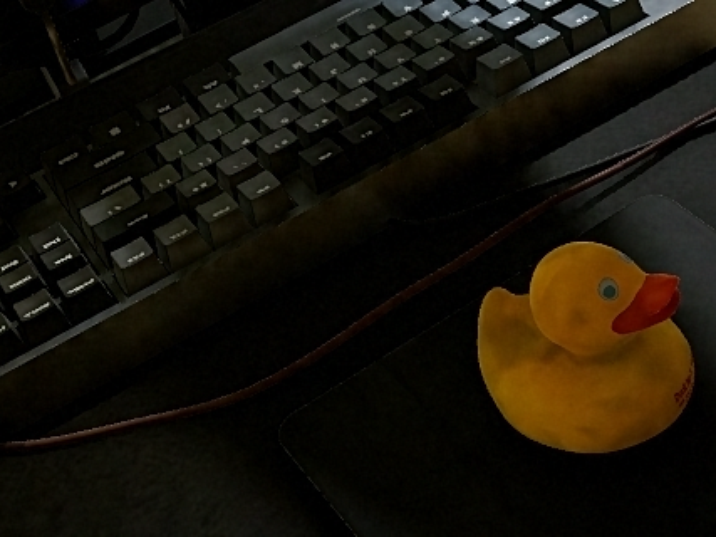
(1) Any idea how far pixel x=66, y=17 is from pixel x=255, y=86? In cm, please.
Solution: 25.5 cm
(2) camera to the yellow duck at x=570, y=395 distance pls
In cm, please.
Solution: 53.2 cm
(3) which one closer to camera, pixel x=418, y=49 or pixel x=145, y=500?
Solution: Pixel x=145, y=500
